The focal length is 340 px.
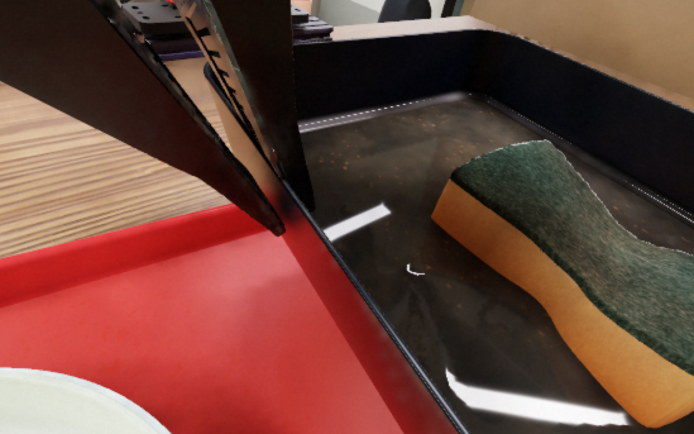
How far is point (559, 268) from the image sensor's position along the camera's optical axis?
10.4 cm

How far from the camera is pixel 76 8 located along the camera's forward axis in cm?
4.7

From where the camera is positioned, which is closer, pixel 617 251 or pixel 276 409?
pixel 617 251

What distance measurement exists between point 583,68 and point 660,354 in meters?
0.159

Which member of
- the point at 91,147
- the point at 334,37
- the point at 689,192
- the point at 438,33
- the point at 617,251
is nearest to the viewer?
the point at 617,251

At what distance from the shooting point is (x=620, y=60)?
583 mm

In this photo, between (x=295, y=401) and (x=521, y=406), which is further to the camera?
(x=295, y=401)

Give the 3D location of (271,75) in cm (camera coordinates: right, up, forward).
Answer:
(-1.5, 2.7, 6.8)

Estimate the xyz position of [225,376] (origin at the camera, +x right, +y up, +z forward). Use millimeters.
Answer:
(-52, -69, 138)

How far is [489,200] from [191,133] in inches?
3.61

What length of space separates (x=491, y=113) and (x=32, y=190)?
0.288 metres

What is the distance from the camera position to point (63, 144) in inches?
9.61

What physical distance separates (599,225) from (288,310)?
134 mm

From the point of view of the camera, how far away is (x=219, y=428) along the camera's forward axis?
0.407ft

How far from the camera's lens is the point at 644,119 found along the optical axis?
0.165m

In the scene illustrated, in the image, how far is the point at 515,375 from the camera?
0.296 ft

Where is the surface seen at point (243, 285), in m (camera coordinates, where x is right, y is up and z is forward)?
(-0.055, -0.037, 0.173)

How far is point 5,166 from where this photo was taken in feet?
0.721

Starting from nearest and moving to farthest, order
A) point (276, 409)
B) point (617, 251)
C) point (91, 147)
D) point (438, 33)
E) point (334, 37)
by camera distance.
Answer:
point (617, 251)
point (276, 409)
point (438, 33)
point (91, 147)
point (334, 37)

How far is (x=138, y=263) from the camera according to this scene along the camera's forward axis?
0.173 metres

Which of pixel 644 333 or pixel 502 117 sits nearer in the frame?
pixel 644 333

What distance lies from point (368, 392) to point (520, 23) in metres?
0.774

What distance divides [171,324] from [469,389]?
13.2 centimetres
